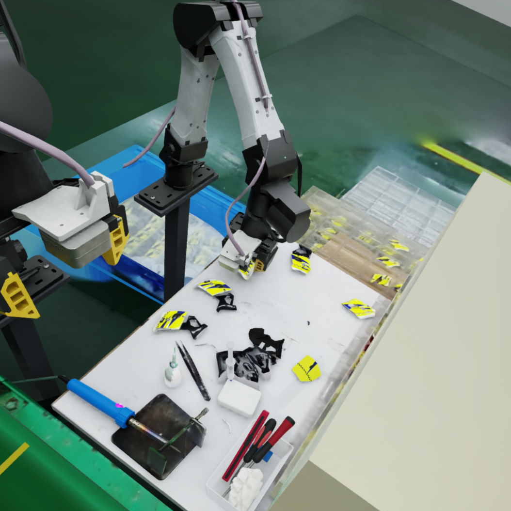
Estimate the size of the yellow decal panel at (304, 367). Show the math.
Real span ~ 4.5 cm
Edge pixels: (299, 361), (314, 380)
Apparent span = sqrt((314 - 299)**2 + (380 - 361)**2) = 24 px
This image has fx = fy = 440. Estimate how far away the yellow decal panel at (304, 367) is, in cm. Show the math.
Distance = focal length * real span / apparent span = 440 * 4.5 / 24 = 82.5 cm
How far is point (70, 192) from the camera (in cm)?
38.2
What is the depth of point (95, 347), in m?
1.604
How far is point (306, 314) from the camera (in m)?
0.919
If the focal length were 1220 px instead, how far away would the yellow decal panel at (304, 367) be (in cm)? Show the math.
Distance = focal length * real span / apparent span = 1220 * 4.5 / 24 = 228.8 cm
